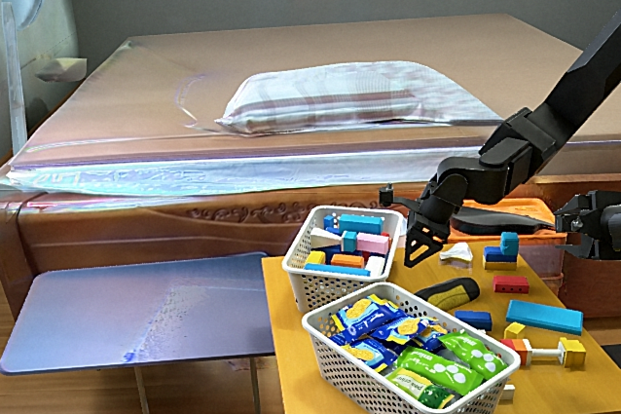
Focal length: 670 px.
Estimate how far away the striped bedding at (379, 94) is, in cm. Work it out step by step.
Actual span ≈ 71.1 cm
Endpoints: (229, 101), (466, 90)
Apparent span = sqrt((466 - 229)^2 + (101 - 90)^2) = 237 px
Distance = focal length * actual span / apparent span = 670 * 71.1 / 237 = 201.0 cm
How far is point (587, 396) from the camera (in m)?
1.09
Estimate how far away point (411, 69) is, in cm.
209.0
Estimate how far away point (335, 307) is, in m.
1.18
